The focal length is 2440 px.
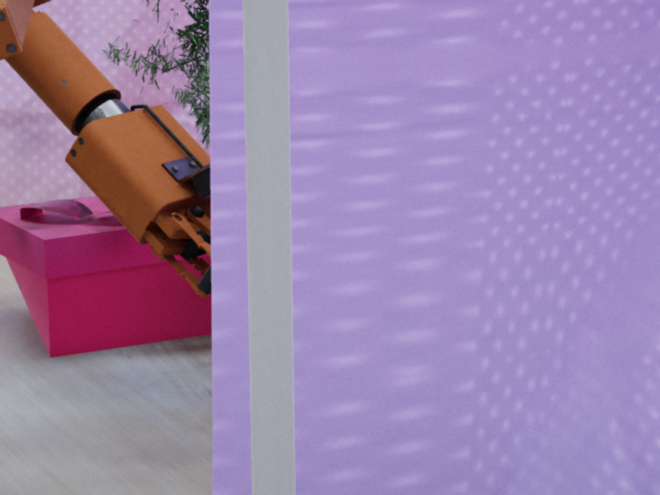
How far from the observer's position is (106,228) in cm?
187.7

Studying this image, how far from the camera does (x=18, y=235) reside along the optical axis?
1.90m

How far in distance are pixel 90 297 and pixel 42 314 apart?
0.128 feet

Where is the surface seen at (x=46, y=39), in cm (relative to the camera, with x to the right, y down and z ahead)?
(-19.4, -14.3, 167.7)

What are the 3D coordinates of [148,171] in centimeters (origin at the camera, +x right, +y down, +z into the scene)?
(-12.1, -5.0, 162.2)

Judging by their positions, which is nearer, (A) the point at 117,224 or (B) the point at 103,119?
(B) the point at 103,119

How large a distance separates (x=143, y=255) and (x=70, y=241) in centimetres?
6.3

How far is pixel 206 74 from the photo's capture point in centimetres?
175.7

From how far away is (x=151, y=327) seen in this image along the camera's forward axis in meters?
1.90

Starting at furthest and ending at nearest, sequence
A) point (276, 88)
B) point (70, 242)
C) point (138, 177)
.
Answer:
point (70, 242) → point (138, 177) → point (276, 88)

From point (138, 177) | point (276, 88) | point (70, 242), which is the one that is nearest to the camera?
point (276, 88)

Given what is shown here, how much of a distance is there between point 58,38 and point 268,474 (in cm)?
63.8

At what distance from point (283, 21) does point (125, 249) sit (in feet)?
2.68

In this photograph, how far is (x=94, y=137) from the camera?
1.63m

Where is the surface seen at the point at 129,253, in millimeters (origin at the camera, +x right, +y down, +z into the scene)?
(-154, 5, 1876)

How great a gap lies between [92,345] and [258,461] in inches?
30.62

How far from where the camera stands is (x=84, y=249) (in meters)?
1.86

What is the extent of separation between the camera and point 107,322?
74.06 inches

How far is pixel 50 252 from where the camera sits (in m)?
1.84

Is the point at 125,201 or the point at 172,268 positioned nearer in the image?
the point at 125,201

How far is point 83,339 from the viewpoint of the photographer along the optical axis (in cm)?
187.4

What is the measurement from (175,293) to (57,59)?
0.961 ft

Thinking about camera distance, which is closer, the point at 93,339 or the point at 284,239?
the point at 284,239
